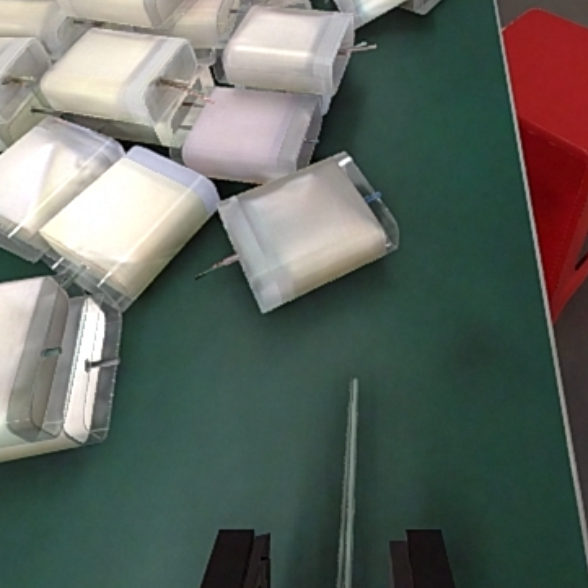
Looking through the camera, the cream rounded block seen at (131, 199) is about 18.4 cm away.
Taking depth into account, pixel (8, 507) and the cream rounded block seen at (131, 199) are 9.2 cm apart.
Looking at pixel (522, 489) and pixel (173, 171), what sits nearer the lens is pixel (522, 489).
